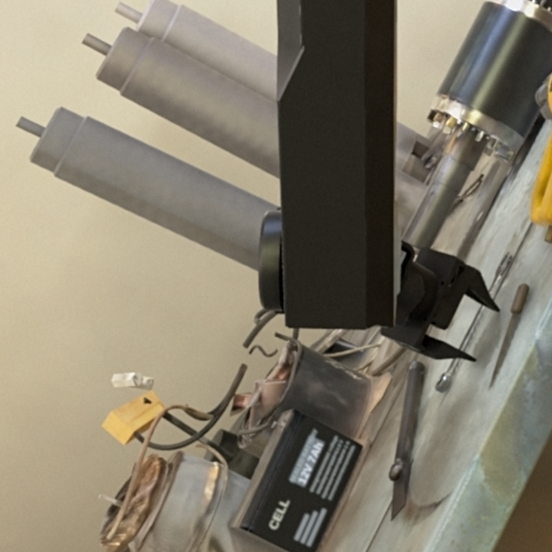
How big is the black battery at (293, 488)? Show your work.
Physical size: about 15.3 cm
Edge pixels: (268, 546), (323, 424)
Size in pixels = sqrt((323 - 268)^2 + (546 - 424)^2) = 134 px
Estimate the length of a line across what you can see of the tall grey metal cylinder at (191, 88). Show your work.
Physical size: about 8.8 cm
Edge pixels: (173, 123), (204, 64)
Size in pixels = sqrt((204 - 173)^2 + (123 - 64)^2) = 67 px
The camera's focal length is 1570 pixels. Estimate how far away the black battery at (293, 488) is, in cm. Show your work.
Distance from the camera = focal length * physical size / size in pixels = 1570 * 15.3 / 134 = 179.3 cm
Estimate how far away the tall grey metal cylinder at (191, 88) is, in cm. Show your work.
Distance from the camera = focal length * physical size / size in pixels = 1570 * 8.8 / 67 = 206.2 cm
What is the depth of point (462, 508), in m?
1.506
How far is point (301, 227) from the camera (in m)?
1.186
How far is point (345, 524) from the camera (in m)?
1.799
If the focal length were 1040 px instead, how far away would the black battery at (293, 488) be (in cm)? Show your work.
Distance from the camera = focal length * physical size / size in pixels = 1040 * 15.3 / 134 = 118.7 cm
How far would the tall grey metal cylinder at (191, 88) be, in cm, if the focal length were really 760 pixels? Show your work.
Distance from the camera = focal length * physical size / size in pixels = 760 * 8.8 / 67 = 99.8 cm
